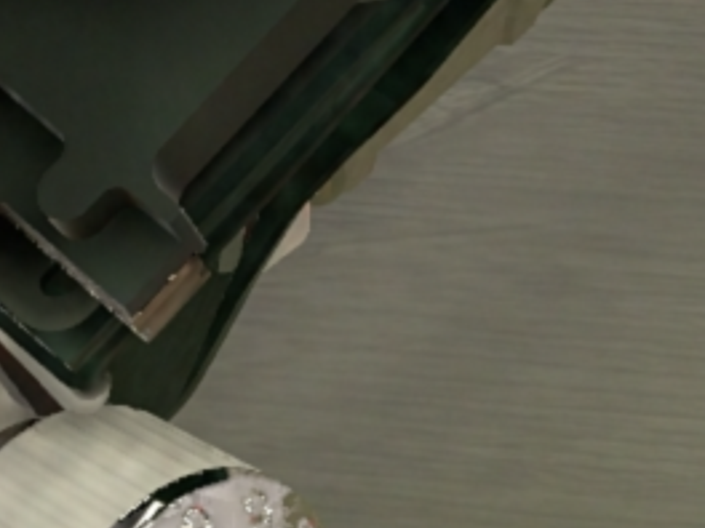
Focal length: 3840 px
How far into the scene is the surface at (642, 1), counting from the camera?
565 millimetres
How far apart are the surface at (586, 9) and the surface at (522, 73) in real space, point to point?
17 millimetres
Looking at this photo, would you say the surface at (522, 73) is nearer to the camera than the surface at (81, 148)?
No
